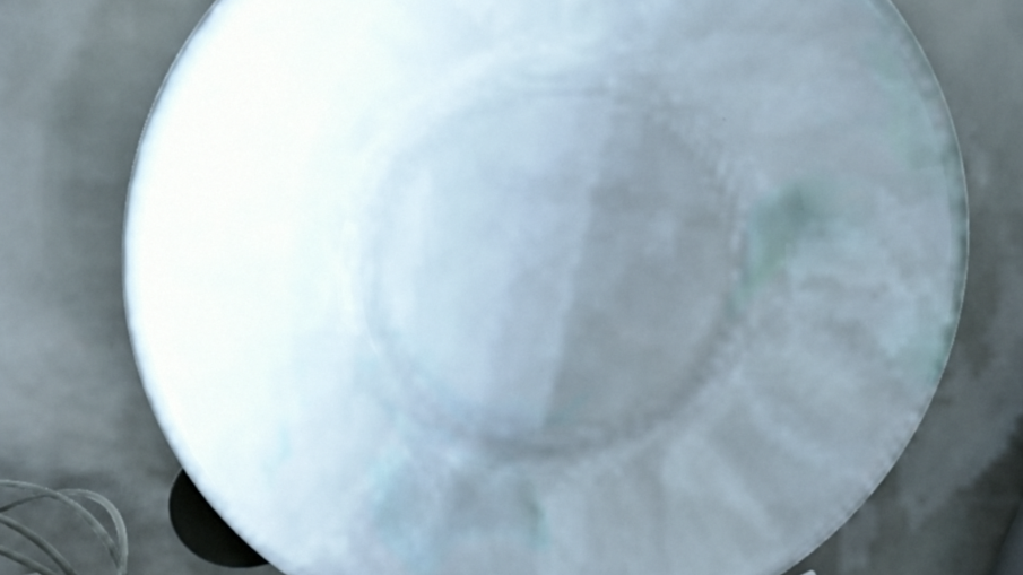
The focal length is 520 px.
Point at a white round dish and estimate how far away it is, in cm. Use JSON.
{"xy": [581, 345], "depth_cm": 12.1}
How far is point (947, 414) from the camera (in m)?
0.142
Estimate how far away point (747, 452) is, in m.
0.115
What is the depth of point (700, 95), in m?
0.105
